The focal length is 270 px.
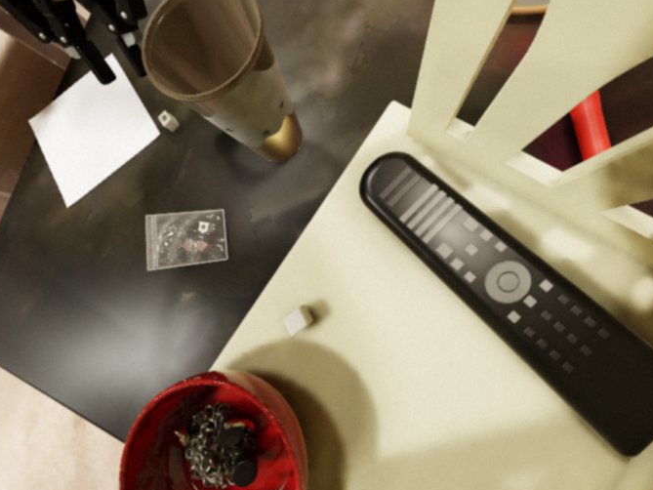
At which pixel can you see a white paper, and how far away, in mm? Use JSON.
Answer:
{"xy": [78, 146], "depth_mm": 392}

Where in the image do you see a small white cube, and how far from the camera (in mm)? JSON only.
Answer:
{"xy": [294, 320], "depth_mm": 204}

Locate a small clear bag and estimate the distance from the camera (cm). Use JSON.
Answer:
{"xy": [182, 237], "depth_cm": 33.0}

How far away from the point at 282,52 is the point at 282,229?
0.772ft

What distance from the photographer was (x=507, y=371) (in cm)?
19.1

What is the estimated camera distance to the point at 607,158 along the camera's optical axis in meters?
0.127

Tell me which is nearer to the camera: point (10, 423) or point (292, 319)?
point (292, 319)

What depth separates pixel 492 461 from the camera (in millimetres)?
189

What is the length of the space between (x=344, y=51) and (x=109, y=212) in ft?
1.243

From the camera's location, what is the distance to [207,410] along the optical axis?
22.1 cm

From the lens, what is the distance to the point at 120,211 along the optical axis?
372 mm

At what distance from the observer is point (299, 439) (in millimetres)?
182

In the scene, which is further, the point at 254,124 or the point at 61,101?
the point at 61,101

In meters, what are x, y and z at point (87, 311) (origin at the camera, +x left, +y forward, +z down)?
(0.316, 0.369, 0.087)

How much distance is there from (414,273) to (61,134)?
531mm

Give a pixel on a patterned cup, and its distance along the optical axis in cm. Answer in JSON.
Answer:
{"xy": [223, 60], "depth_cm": 24.5}

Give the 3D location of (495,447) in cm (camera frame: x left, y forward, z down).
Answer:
(-11.5, 19.0, 13.6)

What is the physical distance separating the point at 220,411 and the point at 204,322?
14.8 cm

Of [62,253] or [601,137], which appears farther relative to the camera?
[62,253]

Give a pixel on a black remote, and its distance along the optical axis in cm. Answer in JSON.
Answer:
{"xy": [409, 197], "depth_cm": 19.0}

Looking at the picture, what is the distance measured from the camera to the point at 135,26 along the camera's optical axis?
26.2 centimetres

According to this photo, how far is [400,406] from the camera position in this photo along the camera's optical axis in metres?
0.202
